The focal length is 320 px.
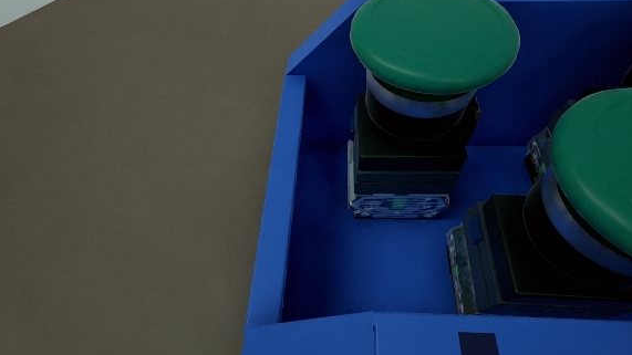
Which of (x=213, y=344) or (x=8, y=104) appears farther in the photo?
(x=8, y=104)

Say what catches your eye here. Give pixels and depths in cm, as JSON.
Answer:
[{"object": "green button", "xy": [428, 66], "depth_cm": 6.8}]

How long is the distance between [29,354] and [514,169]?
20.8 centimetres

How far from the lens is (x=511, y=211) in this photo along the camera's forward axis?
0.281 feet

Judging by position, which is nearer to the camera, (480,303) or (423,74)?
(423,74)

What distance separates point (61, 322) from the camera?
126mm

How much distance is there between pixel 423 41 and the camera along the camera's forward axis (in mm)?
72

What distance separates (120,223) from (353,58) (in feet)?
0.405

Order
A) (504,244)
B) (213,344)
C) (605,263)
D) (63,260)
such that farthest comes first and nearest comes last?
1. (63,260)
2. (213,344)
3. (504,244)
4. (605,263)

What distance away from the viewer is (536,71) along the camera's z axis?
0.116 m

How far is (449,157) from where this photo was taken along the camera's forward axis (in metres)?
0.097

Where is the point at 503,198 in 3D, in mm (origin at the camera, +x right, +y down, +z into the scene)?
(52, 6, 88)

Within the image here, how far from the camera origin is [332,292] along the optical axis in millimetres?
121

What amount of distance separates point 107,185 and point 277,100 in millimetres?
95

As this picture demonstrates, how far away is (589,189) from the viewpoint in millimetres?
51

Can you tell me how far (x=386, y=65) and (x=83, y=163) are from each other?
16.5 centimetres

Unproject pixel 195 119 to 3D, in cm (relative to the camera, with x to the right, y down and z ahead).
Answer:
(-6.5, -3.1, 17.9)

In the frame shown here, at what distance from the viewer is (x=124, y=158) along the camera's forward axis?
16.8 cm
